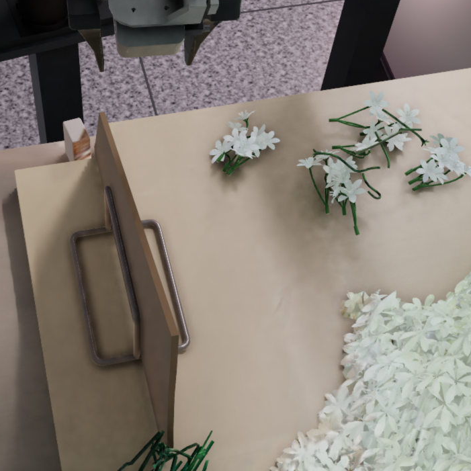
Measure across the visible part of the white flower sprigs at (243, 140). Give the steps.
True size ~ 6.6 cm
Edge pixels: (216, 161), (264, 125)
Size in the image = sqrt((264 - 216)**2 + (161 - 125)**2) = 60 px
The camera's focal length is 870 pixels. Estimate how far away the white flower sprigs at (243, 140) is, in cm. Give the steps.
Distance from the camera = focal length * true size / size in the image = 870 * 6.6 / 60 = 95.7 cm
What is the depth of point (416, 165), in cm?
93.0
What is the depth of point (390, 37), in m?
1.447
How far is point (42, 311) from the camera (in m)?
0.813
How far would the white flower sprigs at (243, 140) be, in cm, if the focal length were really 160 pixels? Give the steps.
Distance from the camera = focal length * true size / size in the image = 160 * 6.6 / 60 = 17.6 cm
